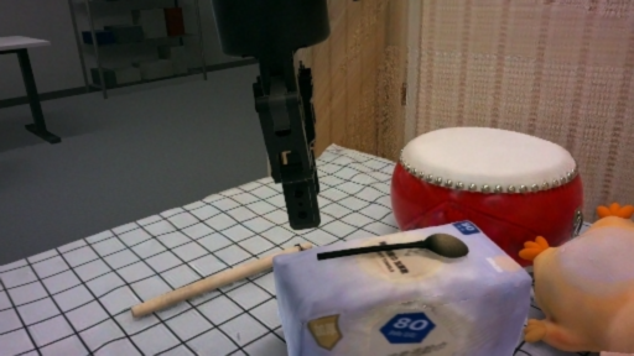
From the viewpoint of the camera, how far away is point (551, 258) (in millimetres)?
482

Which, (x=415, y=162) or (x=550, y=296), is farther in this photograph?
(x=415, y=162)

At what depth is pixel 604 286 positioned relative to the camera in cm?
42.9

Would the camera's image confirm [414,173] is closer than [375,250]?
No

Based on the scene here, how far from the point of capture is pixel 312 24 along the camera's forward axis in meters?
0.313

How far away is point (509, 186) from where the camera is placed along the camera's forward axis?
1.818 ft

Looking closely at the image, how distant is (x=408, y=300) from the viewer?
0.408 metres

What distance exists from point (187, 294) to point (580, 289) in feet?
1.326

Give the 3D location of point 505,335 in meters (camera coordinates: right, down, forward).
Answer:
(0.166, 0.139, 0.445)

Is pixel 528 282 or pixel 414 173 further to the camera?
pixel 414 173

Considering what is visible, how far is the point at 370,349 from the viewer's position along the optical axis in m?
0.410

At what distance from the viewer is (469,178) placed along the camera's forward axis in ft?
1.856

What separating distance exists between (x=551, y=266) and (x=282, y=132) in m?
0.315

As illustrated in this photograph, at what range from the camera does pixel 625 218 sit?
1.677ft

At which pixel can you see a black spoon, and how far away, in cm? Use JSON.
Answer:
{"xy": [456, 247], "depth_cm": 44.8}

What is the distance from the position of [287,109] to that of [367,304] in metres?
0.188

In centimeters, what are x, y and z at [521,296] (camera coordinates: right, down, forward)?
(17.6, 10.2, 43.5)
